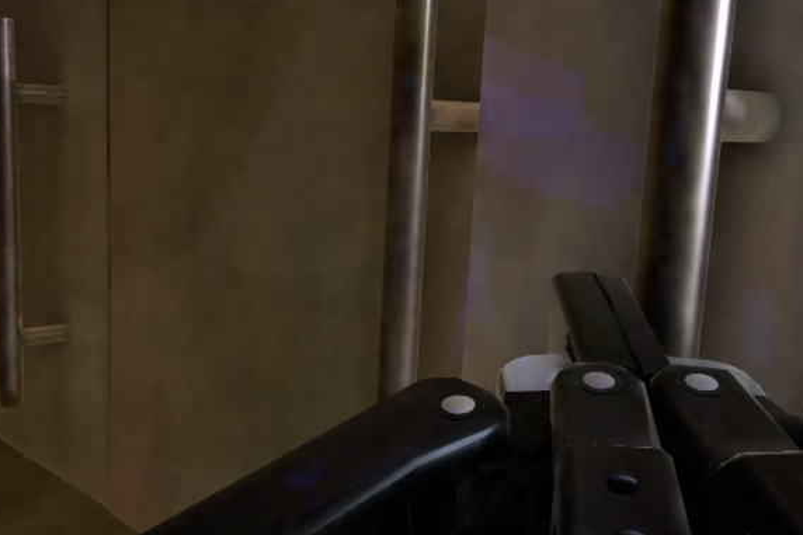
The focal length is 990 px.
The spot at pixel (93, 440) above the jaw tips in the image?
Nope.
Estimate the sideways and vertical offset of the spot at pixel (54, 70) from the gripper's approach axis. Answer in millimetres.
Go 212 mm left and 26 mm down.
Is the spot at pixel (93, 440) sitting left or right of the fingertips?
That's left.
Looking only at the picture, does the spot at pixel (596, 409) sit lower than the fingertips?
Yep.
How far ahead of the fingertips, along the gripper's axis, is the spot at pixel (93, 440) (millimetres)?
Estimated 292 mm.
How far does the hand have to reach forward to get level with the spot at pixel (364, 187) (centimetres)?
Around 18.2 cm forward.
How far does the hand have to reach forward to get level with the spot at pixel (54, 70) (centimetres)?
Approximately 35.9 cm.
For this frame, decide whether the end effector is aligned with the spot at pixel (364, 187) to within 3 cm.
nope
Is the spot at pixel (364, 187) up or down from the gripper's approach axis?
Move down.
